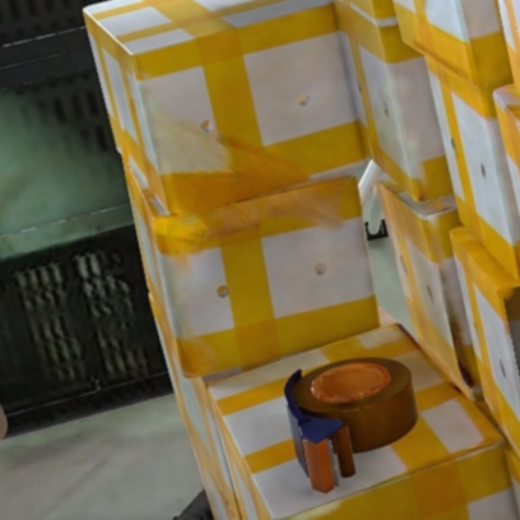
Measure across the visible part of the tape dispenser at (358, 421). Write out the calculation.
Real size ≈ 12.0 cm
Opposite edges: (291, 435), (416, 410)
Apparent size = √((416 - 291)² + (435 - 410)²) = 127 px
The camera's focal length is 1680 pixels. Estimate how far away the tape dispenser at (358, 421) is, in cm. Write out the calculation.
Depth = focal length × real size / apparent size = 1680 × 12.0 / 127 = 158.7 cm
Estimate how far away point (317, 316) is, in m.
1.778
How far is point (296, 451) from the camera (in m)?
1.545
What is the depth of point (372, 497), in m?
1.466
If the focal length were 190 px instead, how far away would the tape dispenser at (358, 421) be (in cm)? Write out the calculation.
Depth = focal length × real size / apparent size = 190 × 12.0 / 127 = 18.0 cm
